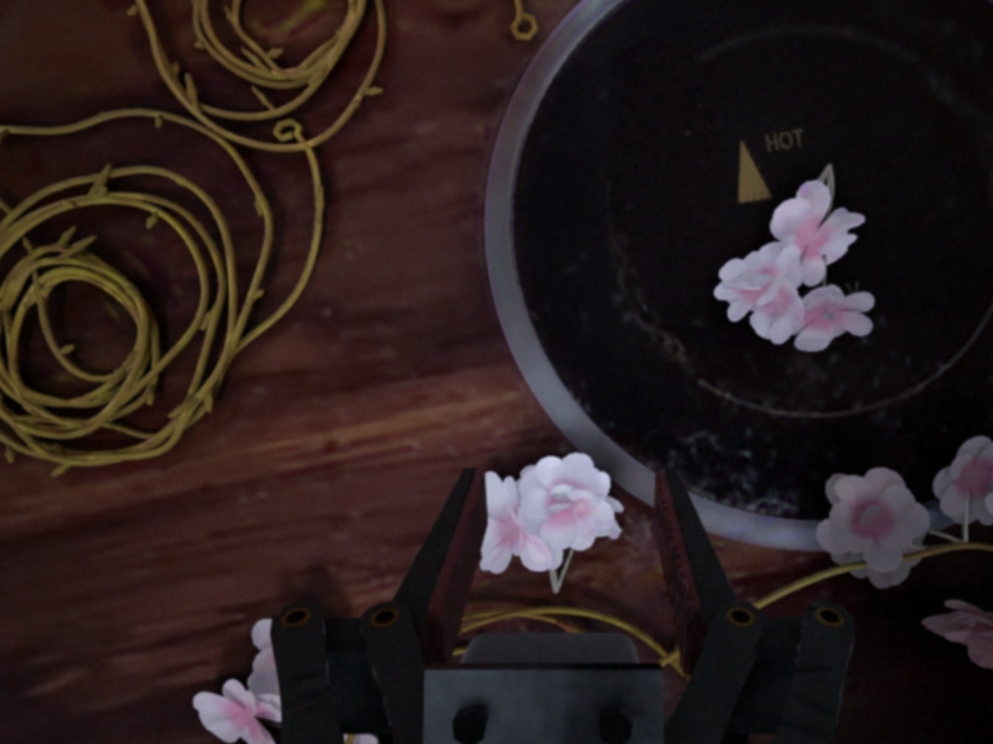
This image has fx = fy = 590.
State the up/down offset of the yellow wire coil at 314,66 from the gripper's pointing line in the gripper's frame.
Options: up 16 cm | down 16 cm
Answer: up 16 cm
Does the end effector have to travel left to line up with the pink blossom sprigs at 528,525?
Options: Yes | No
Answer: Yes
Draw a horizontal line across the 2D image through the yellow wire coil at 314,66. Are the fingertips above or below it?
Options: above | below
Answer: below
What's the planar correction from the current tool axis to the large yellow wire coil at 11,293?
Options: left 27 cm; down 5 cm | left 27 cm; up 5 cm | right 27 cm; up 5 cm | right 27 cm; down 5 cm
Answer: left 27 cm; up 5 cm
